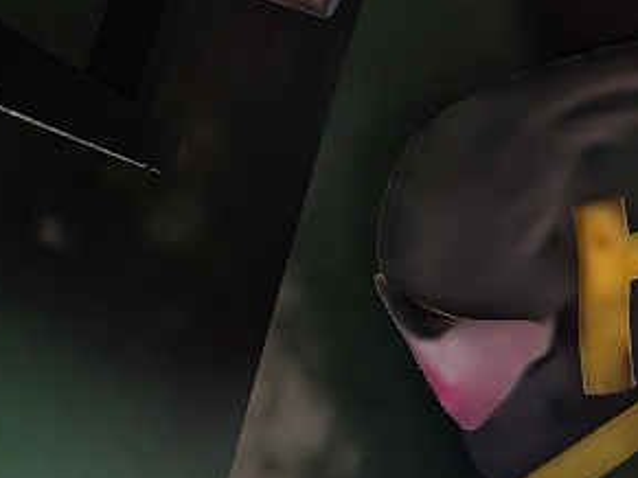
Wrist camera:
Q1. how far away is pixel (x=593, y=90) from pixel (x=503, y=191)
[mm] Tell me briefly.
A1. They're about 50 mm apart.

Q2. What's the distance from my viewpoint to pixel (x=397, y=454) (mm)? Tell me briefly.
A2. Approximately 320 mm.

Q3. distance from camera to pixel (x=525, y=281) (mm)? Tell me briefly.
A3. 301 mm.

